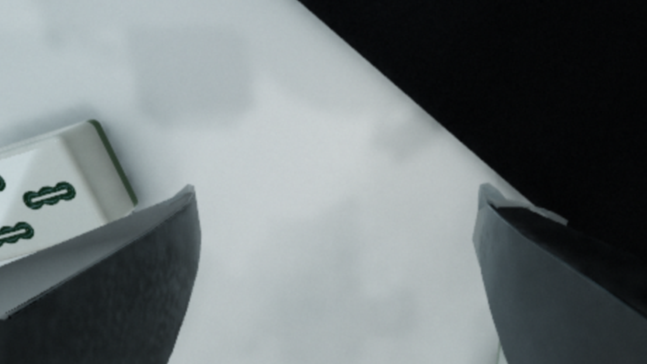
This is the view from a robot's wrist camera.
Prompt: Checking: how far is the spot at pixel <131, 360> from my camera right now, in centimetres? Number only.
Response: 7.5

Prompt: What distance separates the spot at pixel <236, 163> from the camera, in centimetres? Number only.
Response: 16.7

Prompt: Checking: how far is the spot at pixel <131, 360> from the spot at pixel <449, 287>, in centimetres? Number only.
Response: 12.5

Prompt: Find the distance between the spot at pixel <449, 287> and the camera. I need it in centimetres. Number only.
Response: 17.6

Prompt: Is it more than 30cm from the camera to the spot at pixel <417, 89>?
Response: no

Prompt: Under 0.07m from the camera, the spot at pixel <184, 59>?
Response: no

